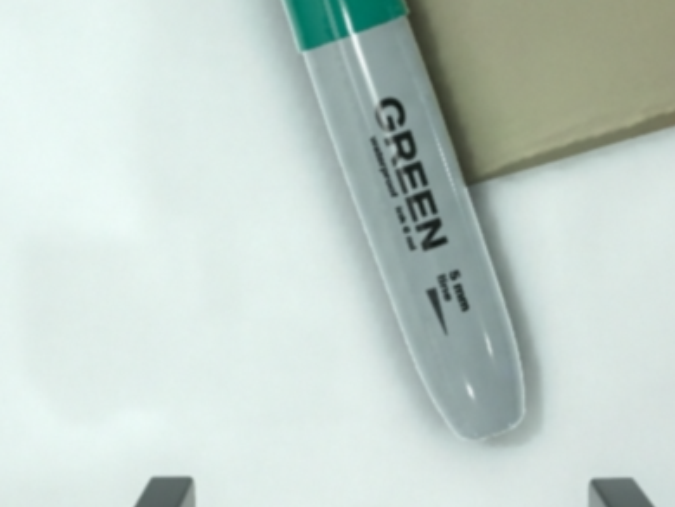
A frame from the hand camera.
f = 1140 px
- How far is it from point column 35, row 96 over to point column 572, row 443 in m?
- 0.133 m.
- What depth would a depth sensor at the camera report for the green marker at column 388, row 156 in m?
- 0.217 m.
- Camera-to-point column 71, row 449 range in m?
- 0.244 m.
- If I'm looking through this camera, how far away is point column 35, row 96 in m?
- 0.232 m.
